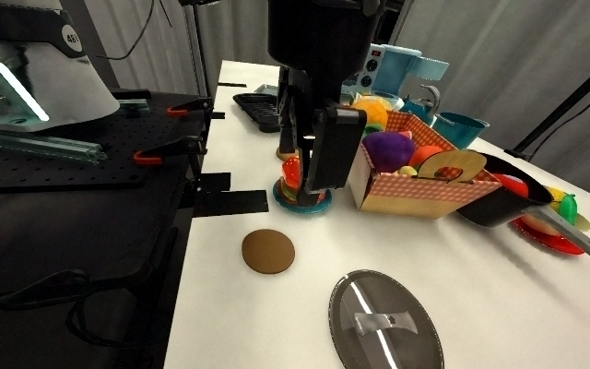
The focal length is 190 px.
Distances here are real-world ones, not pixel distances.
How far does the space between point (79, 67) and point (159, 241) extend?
0.314 meters

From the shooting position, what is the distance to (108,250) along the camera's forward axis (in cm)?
21.1

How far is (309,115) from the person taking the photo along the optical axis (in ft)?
0.450

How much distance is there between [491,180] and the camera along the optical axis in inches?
10.01

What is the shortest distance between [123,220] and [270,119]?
0.412 m

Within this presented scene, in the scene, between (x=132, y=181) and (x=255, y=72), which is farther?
(x=255, y=72)

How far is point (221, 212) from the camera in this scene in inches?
10.65

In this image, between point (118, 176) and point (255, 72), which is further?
point (255, 72)

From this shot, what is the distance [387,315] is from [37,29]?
0.543m

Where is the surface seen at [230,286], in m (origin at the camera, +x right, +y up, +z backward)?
(-0.068, -0.109, -0.199)

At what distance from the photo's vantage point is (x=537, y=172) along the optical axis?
527 millimetres

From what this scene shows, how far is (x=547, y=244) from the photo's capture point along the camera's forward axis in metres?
0.294

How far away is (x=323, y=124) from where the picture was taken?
11.0 centimetres

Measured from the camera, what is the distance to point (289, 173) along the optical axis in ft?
0.872

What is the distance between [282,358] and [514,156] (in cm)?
85.2

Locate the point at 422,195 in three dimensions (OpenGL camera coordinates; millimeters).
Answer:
(180, -15, -264)

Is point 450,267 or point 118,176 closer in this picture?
point 450,267
